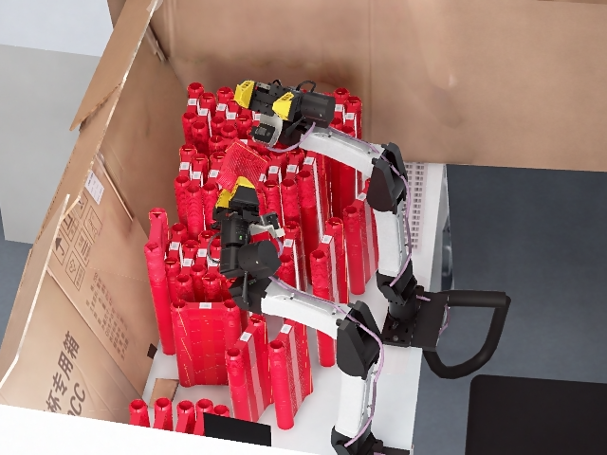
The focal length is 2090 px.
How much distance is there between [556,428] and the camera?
16.338ft

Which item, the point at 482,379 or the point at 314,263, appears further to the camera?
the point at 482,379

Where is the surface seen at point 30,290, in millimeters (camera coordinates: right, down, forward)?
(-536, 124, 4095)

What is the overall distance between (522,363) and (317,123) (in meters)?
1.460

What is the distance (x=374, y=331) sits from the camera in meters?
4.213

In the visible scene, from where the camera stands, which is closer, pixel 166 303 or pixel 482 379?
pixel 166 303

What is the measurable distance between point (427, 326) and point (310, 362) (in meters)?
0.289

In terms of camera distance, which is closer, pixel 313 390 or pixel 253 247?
pixel 253 247

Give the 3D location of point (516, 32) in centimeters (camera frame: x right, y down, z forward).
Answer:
(50.7, -46.4, 497.2)

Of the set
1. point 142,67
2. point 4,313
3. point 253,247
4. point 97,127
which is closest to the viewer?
point 253,247

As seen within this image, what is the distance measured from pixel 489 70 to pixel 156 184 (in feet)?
2.794

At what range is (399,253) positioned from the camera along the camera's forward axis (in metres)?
4.689

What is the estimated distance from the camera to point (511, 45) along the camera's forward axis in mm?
4996

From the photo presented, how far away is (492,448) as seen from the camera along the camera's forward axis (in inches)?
194.30

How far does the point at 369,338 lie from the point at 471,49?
1071mm

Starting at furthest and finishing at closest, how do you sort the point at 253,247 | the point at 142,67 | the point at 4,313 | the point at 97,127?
1. the point at 4,313
2. the point at 142,67
3. the point at 97,127
4. the point at 253,247

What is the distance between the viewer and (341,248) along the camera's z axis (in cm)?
462.1

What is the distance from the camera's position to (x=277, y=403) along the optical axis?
4.529 metres

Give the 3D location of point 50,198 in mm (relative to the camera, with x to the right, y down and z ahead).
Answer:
(-728, -83, 6004)

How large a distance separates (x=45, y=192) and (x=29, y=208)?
0.086m

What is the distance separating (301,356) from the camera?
4.568m

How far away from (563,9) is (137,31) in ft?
3.345

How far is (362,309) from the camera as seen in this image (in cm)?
418.7
